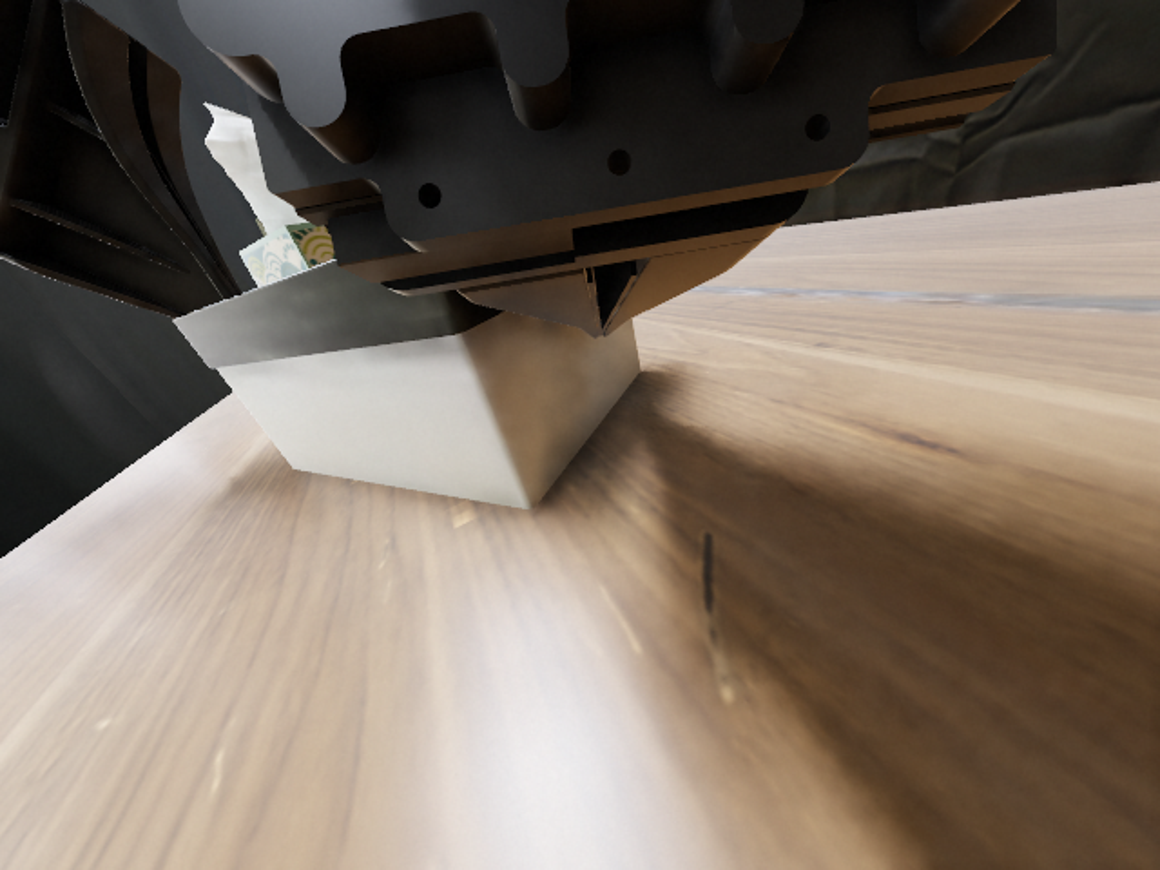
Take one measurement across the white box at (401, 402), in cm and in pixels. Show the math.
Actual span ≈ 16.9 cm
Opposite edges: (235, 393), (605, 415)
Span in the image = sqrt((605 - 235)^2 + (415 - 393)^2) = 371 px
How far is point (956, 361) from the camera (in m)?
0.133
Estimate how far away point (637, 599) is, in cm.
8.4
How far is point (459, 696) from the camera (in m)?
0.075
